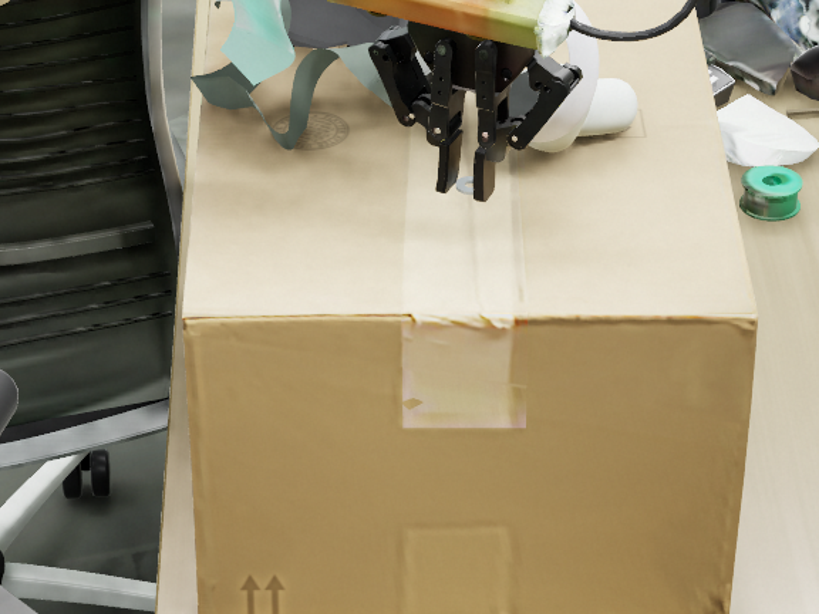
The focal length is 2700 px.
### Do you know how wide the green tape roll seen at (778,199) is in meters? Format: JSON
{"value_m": 0.04}

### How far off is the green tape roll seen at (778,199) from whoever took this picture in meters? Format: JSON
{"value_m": 2.20}

